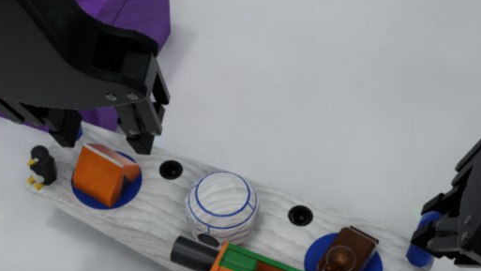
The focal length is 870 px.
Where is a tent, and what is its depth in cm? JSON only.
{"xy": [100, 181], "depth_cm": 49.7}
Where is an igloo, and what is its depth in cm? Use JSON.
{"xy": [219, 193], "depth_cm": 46.7}
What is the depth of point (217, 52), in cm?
61.2
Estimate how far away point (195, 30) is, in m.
0.625
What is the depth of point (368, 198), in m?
0.543
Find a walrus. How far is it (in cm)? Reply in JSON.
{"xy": [341, 254], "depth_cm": 44.6}
